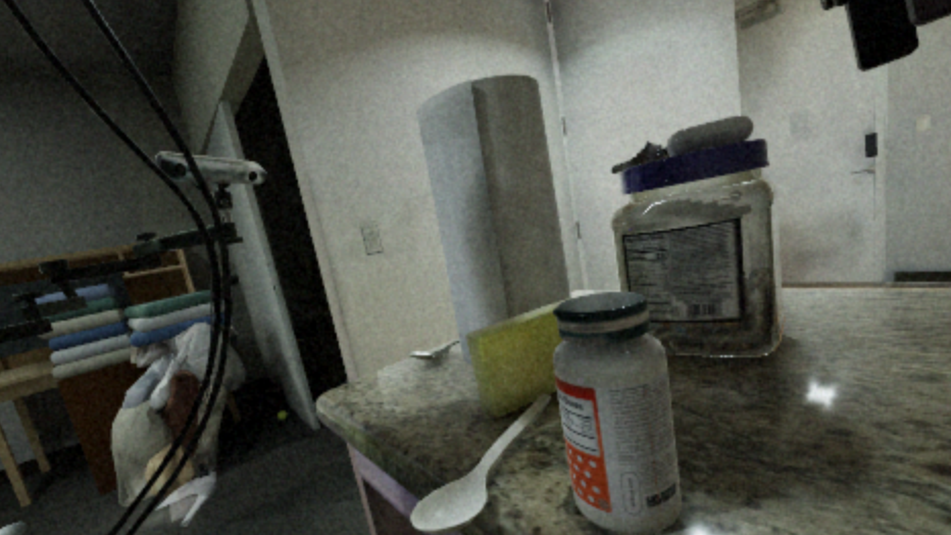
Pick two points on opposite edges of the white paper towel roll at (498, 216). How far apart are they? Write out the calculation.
Real size ≈ 12.5 cm
Edges: (438, 228), (556, 206)
Size in pixels = √((556 - 438)² + (228 - 206)²) = 120 px
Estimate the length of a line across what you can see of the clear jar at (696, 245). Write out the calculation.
Real size ≈ 14.5 cm
Edges: (693, 182), (702, 354)
Size in pixels = √((702 - 693)² + (354 - 182)²) = 172 px
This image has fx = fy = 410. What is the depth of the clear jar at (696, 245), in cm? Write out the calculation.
Distance = focal length · real size / size in pixels = 410 · 14.5 / 172 = 34.6 cm
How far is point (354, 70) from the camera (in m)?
1.693
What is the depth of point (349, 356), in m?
1.756
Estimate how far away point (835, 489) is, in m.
0.189
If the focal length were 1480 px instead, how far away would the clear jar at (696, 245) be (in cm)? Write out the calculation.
Distance = focal length · real size / size in pixels = 1480 · 14.5 / 172 = 124.8 cm
